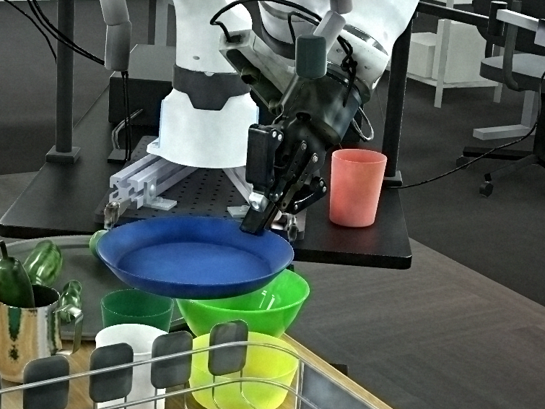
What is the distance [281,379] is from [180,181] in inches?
29.67

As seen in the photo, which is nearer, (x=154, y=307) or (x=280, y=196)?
(x=280, y=196)

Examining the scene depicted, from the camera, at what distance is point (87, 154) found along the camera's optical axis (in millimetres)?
2055

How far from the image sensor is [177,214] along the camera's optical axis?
1.74 m

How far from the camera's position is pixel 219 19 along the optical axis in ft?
5.62

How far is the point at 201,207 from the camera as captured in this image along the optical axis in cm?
178.3

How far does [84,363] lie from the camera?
51.11 inches

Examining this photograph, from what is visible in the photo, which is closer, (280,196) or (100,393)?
(100,393)

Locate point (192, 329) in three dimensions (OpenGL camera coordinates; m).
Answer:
(-0.090, -0.141, -1.347)

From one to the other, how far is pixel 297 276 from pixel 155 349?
1.190 feet

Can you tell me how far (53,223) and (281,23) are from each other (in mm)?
568

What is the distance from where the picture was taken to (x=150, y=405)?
1164mm

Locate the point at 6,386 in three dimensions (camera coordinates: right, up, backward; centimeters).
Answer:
(-27.7, -18.8, -123.5)

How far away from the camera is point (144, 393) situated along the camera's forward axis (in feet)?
3.79

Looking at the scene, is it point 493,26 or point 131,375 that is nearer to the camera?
point 131,375

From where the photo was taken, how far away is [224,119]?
1.76 metres

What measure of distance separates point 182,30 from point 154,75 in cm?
54.9
